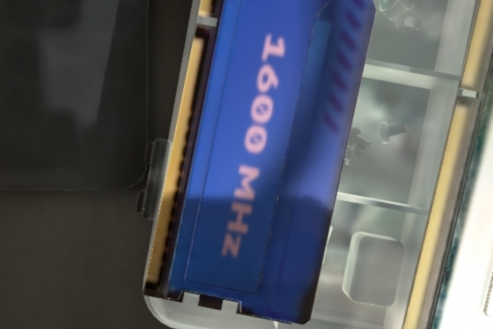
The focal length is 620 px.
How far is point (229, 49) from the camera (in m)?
0.117
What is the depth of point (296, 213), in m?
0.119
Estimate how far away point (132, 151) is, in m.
0.173
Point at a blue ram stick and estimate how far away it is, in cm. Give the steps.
Location: (283, 0)
Opposite edges: (184, 84), (353, 117)
Size in pixels = √((353 - 184)² + (117 - 84)²) = 172 px
Physical size ≈ 3.3 cm
Distance from the camera = focal length · physical size / size in pixels = 620 · 3.3 / 172 = 11.9 cm
